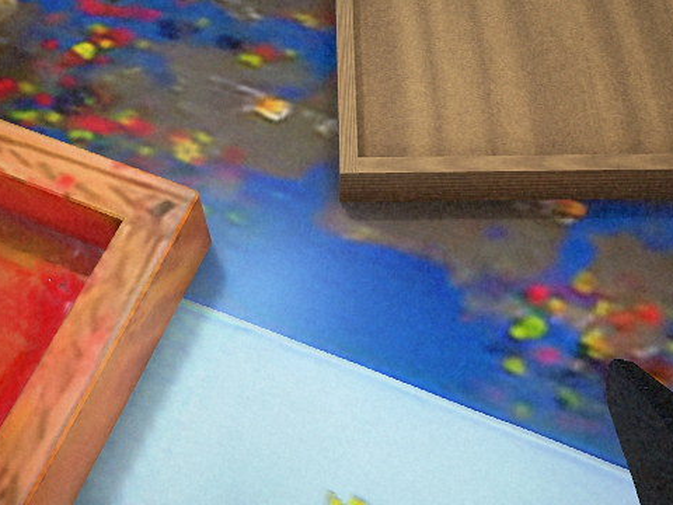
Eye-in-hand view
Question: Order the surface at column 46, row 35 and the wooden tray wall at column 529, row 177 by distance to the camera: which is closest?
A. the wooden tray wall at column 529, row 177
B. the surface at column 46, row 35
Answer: A.

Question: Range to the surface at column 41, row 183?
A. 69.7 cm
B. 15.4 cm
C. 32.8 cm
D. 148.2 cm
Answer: C.

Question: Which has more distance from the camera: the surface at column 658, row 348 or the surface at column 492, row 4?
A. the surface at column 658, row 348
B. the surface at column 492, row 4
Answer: B.

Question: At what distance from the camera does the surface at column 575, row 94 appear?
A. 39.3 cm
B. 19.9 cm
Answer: A.

